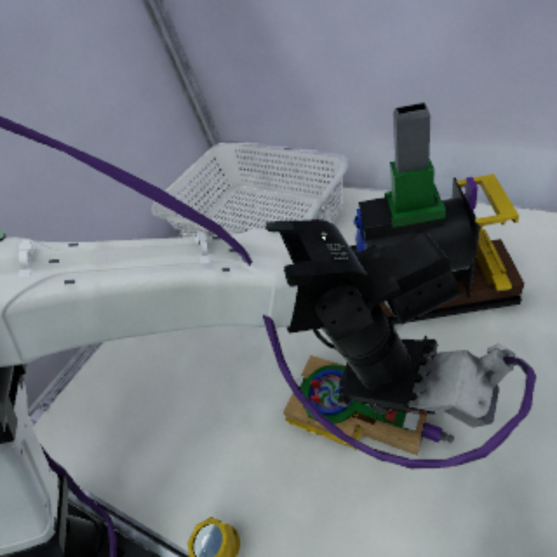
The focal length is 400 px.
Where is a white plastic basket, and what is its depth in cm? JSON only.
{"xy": [328, 202], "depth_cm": 76.5}
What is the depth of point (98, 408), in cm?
64.3
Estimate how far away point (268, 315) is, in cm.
27.9
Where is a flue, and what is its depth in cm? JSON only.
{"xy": [406, 143], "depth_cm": 45.1}
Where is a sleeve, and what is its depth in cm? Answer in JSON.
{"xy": [415, 192], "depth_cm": 49.7}
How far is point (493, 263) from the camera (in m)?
0.60
